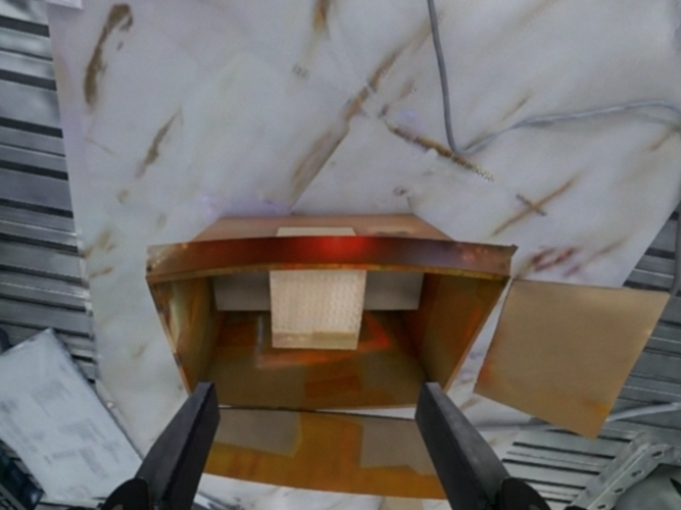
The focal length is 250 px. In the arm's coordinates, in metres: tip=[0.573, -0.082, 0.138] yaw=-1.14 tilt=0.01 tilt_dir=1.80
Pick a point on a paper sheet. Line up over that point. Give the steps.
Paper sheet: pixel (47, 332)
Spot straight below the gripper: (314, 310)
Error right in the image ≈ -0.331 m
Error up in the image ≈ -0.119 m
Image right, in the arm's axes = (cos(yaw), sin(yaw)) = (cos(-1.14), sin(-1.14)) = (0.418, -0.909)
Image up, in the arm's axes = (-sin(yaw), cos(yaw)) = (0.909, 0.418)
Move = error right × image right + error up × image up = -0.331 × (0.418, -0.909) + (-0.119) × (0.909, 0.418) = (-0.247, 0.251) m
New position = tip + move = (0.573, -0.082) + (-0.247, 0.251) = (0.326, 0.169) m
Distance to move = √((-0.247)² + 0.251²) = 0.352 m
Lined up before moving (within 0.02 m)? 0.352 ≥ 0.02, so no
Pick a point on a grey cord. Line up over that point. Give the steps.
Grey cord: pixel (679, 243)
Spot straight below the gripper: (314, 310)
Error right in the image ≈ 0.374 m
Error up in the image ≈ 0.007 m
Image right, in the arm's axes = (cos(yaw), sin(yaw)) = (cos(-1.14), sin(-1.14)) = (0.418, -0.909)
Image up, in the arm's axes = (-sin(yaw), cos(yaw)) = (0.909, 0.418)
Move = error right × image right + error up × image up = 0.374 × (0.418, -0.909) + 0.007 × (0.909, 0.418) = (0.163, -0.337) m
New position = tip + move = (0.573, -0.082) + (0.163, -0.337) = (0.736, -0.419) m
Distance to move = √(0.163² + (-0.337)²) = 0.374 m
Lined up before moving (within 0.02 m)? 0.374 ≥ 0.02, so no
